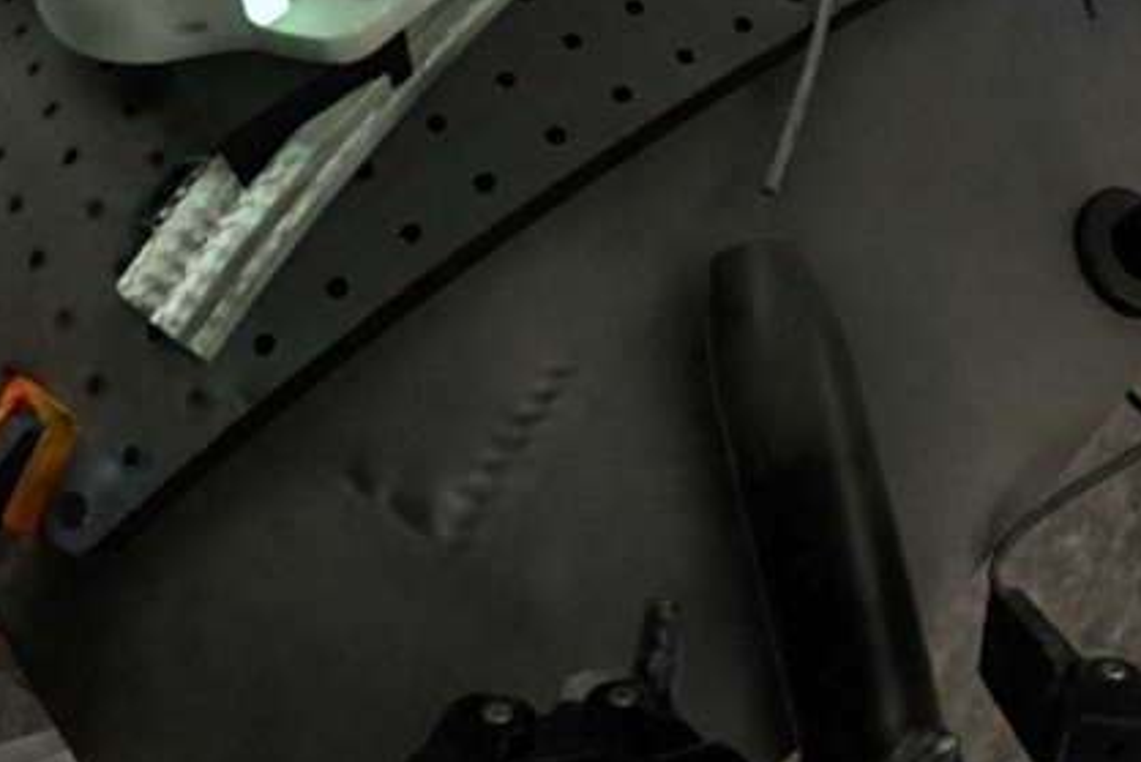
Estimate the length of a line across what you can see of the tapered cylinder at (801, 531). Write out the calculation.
Real size ≈ 3.7 cm
Opposite edges: (750, 544), (895, 508)
Size in the image = sqrt((895 - 750)^2 + (544 - 508)^2) = 149 px
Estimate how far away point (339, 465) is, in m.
0.204
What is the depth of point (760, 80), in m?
0.256
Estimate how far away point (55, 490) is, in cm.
17.2
